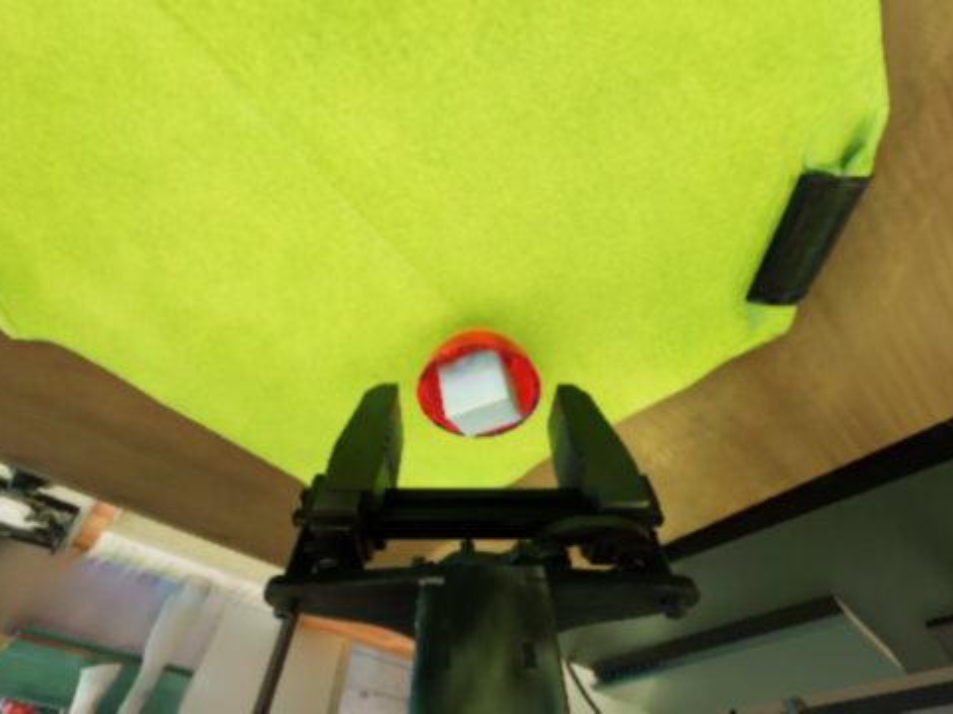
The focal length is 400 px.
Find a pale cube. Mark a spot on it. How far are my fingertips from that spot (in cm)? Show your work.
Where the fingertips would meet: at (475, 408), depth ≈ 14.4 cm
Pale cube: at (471, 385), depth ≈ 14.4 cm
Ahead = object depth − fingertip depth = 14.4 − 14.4 = 0.0 cm
Right of the fingertips ≈ -0.1 cm
Down from the fingertips ≈ -0.8 cm
Distance = √(ahead² + right² + down²) = √(0.0² + (-0.1)² + (-0.8)²) = 0.8 cm
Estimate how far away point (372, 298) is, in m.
0.16
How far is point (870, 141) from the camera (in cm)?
12.3
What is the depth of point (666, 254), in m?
0.15
